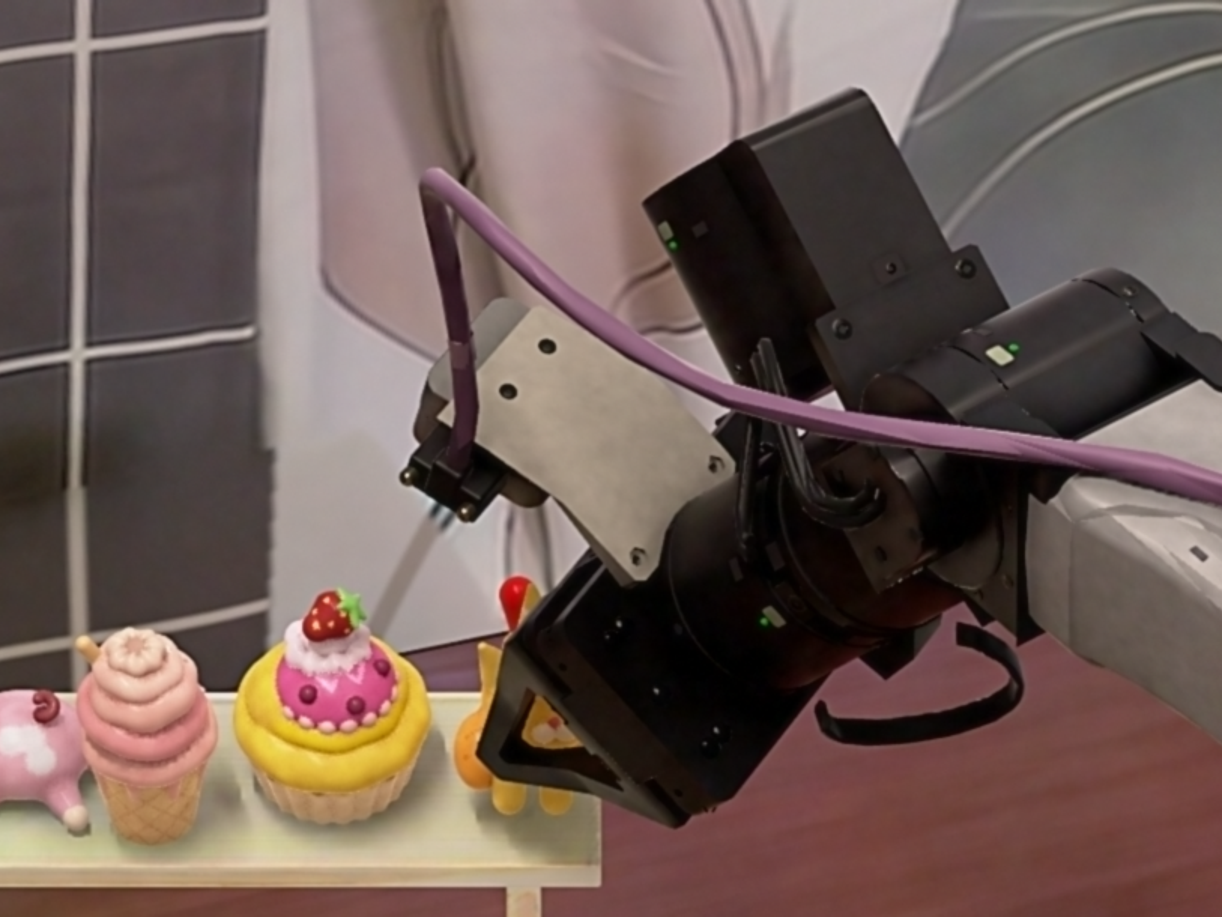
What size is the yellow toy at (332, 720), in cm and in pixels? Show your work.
Actual size ≈ 5.4 cm
Edge pixels: (276, 646), (393, 801)
Size in the image = sqrt((393 - 276)^2 + (801 - 646)^2) = 194 px
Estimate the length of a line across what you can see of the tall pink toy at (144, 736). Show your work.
Actual size ≈ 3.8 cm
Edge pixels: (81, 745), (217, 726)
Size in the image = sqrt((217 - 81)^2 + (745 - 726)^2) = 137 px
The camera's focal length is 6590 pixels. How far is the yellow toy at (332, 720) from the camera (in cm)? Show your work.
Depth = focal length * actual size / size in the image = 6590 * 5.4 / 194 = 183.4 cm
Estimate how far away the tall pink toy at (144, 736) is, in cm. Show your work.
Depth = focal length * actual size / size in the image = 6590 * 3.8 / 137 = 182.8 cm
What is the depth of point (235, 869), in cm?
182.6
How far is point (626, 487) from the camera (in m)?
1.712
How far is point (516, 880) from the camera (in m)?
1.827
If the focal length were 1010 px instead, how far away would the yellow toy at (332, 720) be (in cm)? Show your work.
Depth = focal length * actual size / size in the image = 1010 * 5.4 / 194 = 28.1 cm
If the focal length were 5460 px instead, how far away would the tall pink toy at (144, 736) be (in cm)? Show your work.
Depth = focal length * actual size / size in the image = 5460 * 3.8 / 137 = 151.4 cm
